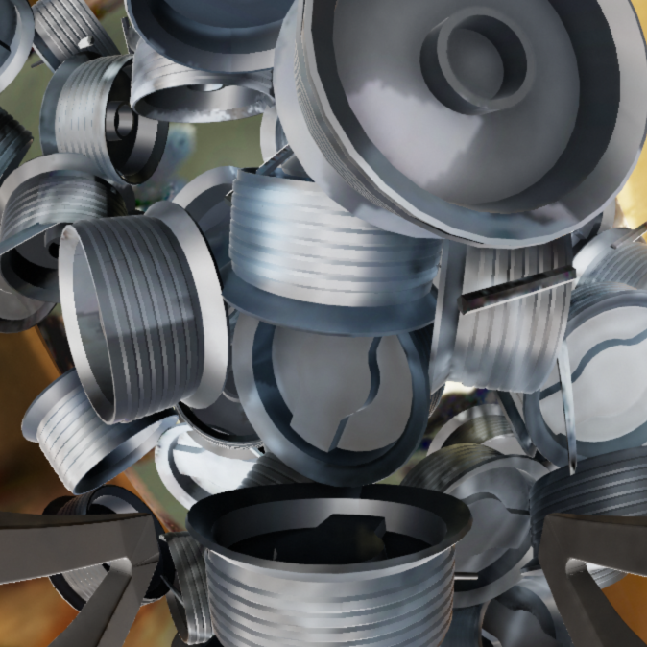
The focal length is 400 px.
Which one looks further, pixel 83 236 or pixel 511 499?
pixel 511 499

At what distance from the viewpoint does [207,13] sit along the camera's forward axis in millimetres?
98

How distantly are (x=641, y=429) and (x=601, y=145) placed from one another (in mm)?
130

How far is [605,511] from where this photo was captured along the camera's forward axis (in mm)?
97

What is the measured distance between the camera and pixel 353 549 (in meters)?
0.097

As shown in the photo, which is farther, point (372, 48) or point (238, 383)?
point (238, 383)

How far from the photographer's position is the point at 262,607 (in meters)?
0.071

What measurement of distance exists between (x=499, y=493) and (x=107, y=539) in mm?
155

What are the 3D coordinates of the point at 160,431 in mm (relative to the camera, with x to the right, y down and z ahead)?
(-86, 58, 198)

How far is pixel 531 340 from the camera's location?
0.098 m

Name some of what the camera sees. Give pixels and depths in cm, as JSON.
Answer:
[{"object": "round cap", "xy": [275, 556], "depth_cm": 9.5}]

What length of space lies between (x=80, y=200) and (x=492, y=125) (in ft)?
0.508

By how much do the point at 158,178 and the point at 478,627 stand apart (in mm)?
288

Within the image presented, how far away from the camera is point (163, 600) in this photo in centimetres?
22.1

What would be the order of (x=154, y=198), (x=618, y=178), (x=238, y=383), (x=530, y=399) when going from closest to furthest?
(x=618, y=178) < (x=530, y=399) < (x=238, y=383) < (x=154, y=198)

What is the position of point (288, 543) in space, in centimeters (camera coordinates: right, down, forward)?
(-1.0, 6.2, 10.2)

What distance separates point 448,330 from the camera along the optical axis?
102 millimetres

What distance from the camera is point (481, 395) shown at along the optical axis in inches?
9.52
